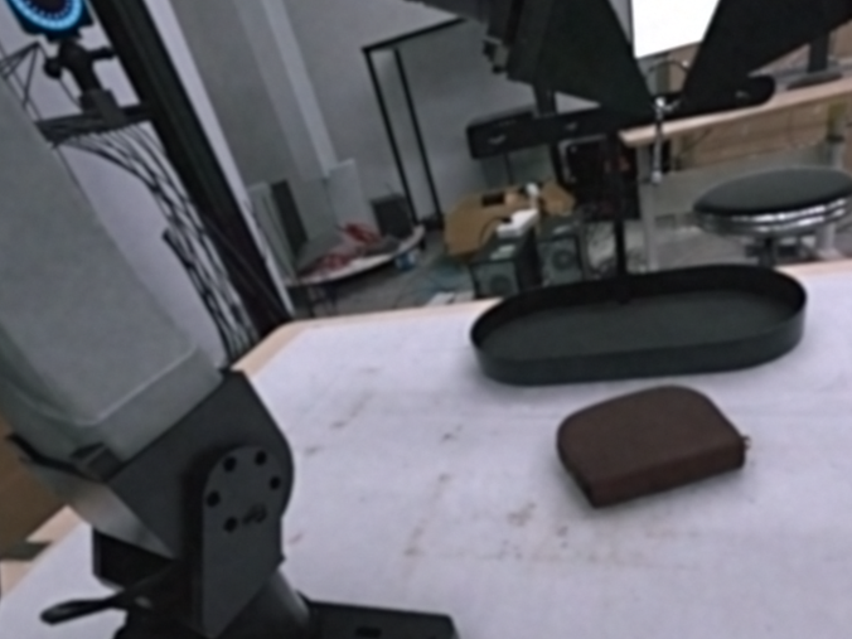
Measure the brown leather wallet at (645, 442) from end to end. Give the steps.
Real span ≈ 10.9 cm
Edge pixels: (562, 467), (728, 419)
Apparent span = √((728 − 562)² + (467 − 419)²) = 173 px
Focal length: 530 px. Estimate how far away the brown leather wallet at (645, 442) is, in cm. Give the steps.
Distance = focal length × real span / apparent span = 530 × 10.9 / 173 = 33.4 cm
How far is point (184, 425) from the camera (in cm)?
19.1
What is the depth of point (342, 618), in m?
0.272
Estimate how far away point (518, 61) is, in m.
0.300
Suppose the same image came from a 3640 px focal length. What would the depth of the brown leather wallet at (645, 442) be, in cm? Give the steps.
Distance = focal length × real span / apparent span = 3640 × 10.9 / 173 = 229.3 cm
